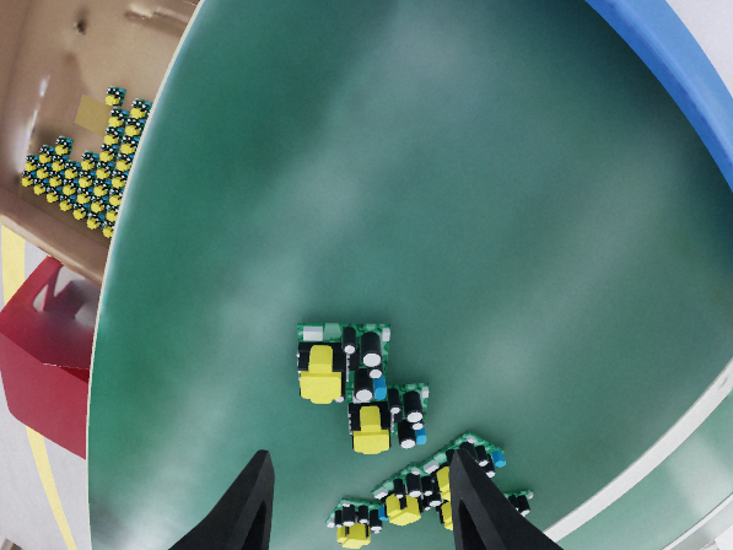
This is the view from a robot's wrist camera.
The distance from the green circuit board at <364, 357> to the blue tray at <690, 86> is 5.4 inches.
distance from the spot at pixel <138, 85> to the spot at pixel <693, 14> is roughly 24.9 inches
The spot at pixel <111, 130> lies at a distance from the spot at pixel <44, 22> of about 9.9 inches.
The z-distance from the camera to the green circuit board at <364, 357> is 5.4 inches.
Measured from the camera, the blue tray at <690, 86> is 2.9 inches away.
